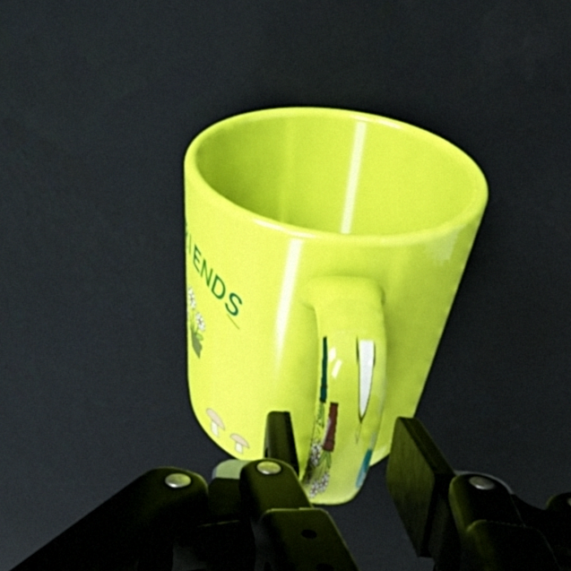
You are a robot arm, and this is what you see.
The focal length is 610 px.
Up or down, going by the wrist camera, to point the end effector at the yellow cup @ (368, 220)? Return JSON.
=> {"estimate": "up"}
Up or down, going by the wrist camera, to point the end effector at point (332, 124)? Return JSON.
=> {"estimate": "up"}
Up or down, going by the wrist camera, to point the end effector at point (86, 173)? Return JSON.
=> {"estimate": "up"}
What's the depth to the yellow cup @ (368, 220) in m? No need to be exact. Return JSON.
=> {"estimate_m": 0.23}
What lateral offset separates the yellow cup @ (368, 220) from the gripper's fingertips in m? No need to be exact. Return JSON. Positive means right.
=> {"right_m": 0.02}
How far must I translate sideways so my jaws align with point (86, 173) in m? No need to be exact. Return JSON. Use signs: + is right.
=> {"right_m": -0.09}
